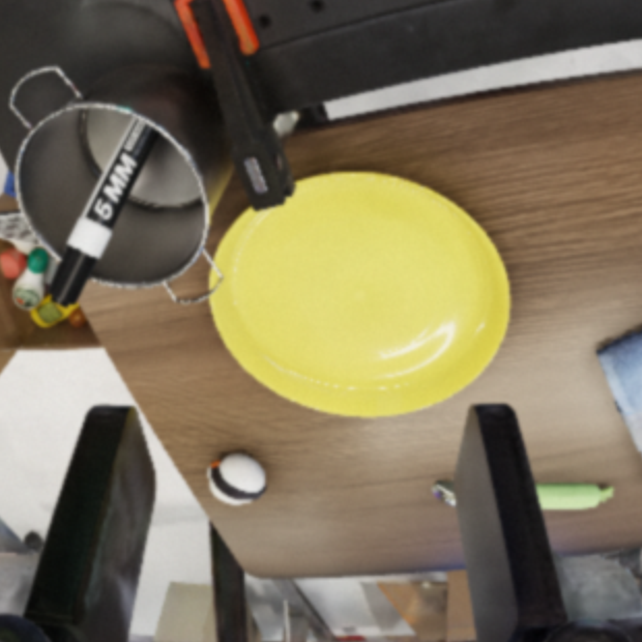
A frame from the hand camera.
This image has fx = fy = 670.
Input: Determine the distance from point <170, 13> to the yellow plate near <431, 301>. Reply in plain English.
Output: They're about 22.9 centimetres apart.
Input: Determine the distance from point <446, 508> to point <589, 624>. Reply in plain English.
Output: They're about 50.6 centimetres apart.
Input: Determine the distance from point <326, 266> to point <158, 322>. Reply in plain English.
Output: They're about 13.2 centimetres apart.
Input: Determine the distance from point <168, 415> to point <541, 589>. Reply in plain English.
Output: They're about 47.1 centimetres apart.
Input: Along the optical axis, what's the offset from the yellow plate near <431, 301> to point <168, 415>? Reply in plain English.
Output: Point <168, 415> is farther by 10.6 centimetres.
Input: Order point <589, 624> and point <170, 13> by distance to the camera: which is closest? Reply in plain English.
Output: Closer: point <589, 624>
